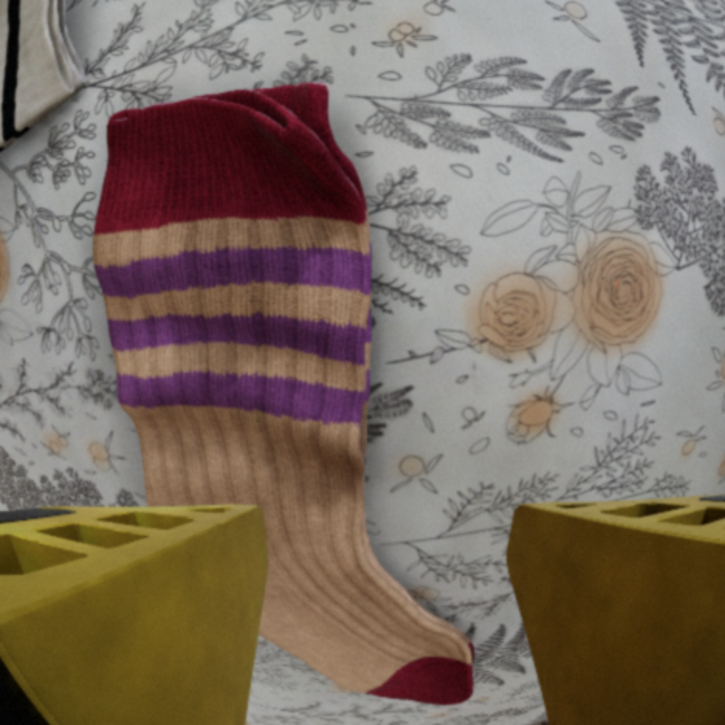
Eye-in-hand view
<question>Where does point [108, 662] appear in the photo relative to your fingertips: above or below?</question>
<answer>In the photo, point [108, 662] is below the fingertips.</answer>
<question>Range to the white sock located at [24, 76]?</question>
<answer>I'd estimate 3.2 inches.</answer>
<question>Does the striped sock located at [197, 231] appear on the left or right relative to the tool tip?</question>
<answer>For the striped sock located at [197, 231], it's left.</answer>
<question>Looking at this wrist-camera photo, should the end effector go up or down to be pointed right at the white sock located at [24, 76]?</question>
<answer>In the picture, up.</answer>
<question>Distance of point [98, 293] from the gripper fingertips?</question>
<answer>Looks like 5.1 inches.</answer>
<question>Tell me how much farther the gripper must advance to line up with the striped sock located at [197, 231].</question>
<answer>Approximately 1.6 inches.</answer>
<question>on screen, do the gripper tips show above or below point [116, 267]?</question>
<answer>The gripper tips appear below point [116, 267] in the photo.</answer>
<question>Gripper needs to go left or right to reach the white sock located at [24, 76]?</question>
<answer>Hmm, left.</answer>
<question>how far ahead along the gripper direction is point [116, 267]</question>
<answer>About 1.7 inches along the axis.</answer>
